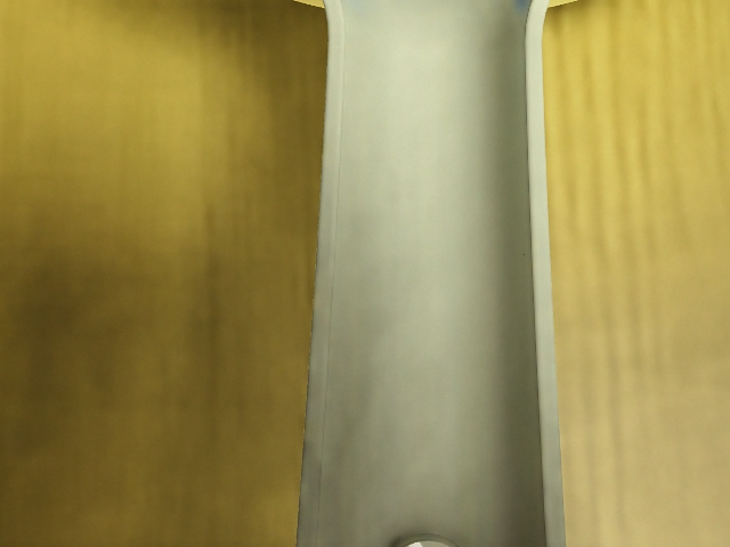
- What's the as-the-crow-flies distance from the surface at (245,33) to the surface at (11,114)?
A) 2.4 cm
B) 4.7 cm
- B
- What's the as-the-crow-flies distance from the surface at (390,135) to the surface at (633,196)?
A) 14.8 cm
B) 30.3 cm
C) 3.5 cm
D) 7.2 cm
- D
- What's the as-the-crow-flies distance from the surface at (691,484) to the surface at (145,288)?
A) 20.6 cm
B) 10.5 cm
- B
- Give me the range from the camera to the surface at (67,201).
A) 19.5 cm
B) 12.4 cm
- A
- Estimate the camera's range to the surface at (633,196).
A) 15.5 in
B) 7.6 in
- B
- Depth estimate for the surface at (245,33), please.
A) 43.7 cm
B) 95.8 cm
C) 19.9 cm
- C
